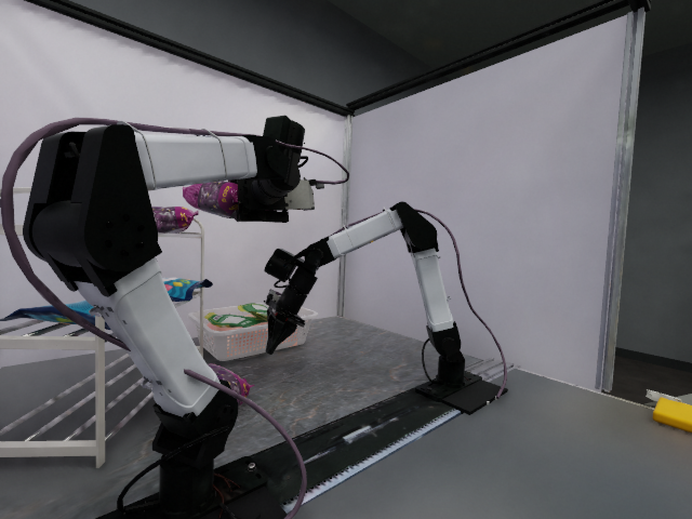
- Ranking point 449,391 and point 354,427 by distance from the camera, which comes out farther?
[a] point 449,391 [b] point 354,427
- a
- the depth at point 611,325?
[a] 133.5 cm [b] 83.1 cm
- b
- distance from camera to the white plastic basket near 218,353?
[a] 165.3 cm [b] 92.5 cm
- b
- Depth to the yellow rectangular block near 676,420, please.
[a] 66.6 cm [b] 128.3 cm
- a
